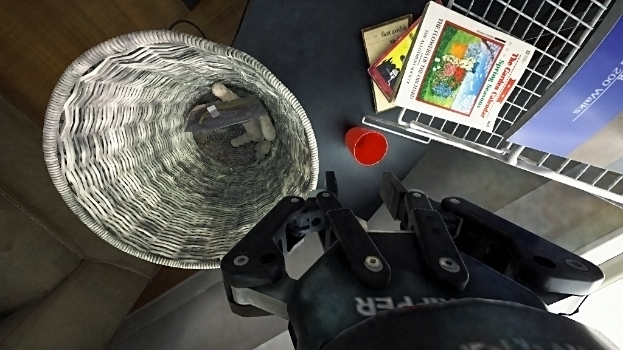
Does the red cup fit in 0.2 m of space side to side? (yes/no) Yes
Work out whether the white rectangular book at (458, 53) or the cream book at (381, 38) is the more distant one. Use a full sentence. Comparing the cream book at (381, 38) and the white rectangular book at (458, 53), the more distant object is the cream book.
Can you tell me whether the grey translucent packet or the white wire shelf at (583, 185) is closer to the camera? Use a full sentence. In the depth comparison of the grey translucent packet and the white wire shelf at (583, 185), the closer one is the white wire shelf.
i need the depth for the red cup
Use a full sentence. The scene depth at the red cup is 0.548 m.
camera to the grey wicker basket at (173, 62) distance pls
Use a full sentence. Measured from the camera, the grey wicker basket at (173, 62) is 0.233 m away.
